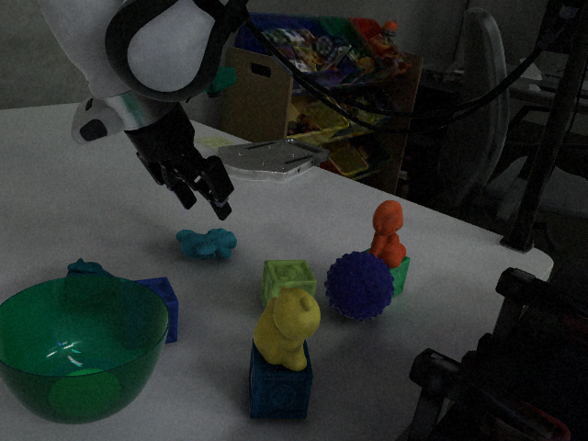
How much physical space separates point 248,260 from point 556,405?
46.9cm

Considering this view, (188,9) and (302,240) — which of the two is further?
(302,240)

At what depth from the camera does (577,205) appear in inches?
71.09

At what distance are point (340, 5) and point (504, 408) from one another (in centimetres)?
230.2

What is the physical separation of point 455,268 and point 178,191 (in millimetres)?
435

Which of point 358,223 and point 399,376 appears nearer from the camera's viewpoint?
point 399,376

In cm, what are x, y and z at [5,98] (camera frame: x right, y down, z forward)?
(-69.9, -29.5, 131.0)

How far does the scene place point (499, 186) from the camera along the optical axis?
187.7 cm

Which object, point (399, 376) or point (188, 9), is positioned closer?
point (188, 9)

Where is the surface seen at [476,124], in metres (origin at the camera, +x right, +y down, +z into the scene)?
(0.627, -0.330, 1.857)

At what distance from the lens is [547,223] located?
184.8cm

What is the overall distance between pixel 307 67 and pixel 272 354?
1.428 meters

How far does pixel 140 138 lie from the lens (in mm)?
626

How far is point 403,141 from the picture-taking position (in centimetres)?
235.4

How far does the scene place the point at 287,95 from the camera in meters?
1.641

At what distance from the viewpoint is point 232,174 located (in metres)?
1.082

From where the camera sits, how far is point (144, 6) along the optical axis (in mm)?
446
